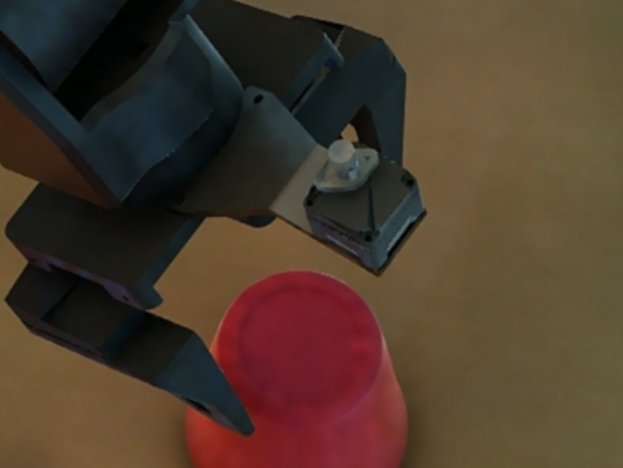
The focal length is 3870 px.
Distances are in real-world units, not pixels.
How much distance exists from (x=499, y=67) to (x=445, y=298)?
0.091 meters

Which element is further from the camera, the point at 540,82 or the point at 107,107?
the point at 540,82

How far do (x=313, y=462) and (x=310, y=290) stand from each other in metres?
0.058

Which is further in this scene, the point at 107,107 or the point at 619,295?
the point at 619,295

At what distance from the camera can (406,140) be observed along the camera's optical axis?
4.509 feet

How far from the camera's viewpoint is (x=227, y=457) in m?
1.292

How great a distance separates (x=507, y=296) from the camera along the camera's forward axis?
4.439 feet

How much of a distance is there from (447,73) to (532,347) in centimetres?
10.8

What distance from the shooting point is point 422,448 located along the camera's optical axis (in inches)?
52.43

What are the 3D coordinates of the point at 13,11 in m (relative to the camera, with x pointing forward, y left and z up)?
(1.098, 0.085, 0.063)

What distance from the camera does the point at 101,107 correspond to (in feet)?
3.697

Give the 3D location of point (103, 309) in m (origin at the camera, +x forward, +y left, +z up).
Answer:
(1.182, 0.064, -0.023)

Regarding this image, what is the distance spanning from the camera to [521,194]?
4.486 feet

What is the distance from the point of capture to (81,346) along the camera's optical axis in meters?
1.183

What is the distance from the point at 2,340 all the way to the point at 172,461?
74 millimetres

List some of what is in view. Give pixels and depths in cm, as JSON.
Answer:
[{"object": "crimson plastic cup", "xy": [332, 394], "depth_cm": 124.9}]

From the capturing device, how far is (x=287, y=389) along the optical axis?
1.250m
